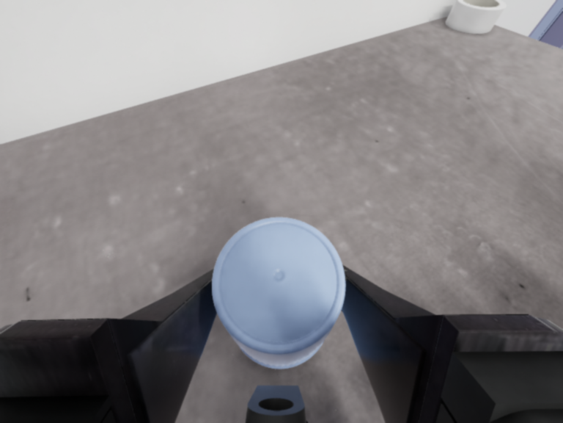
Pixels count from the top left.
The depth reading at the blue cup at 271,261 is 96 millimetres.
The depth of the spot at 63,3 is 273 millimetres.
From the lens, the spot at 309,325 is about 84 millimetres away.
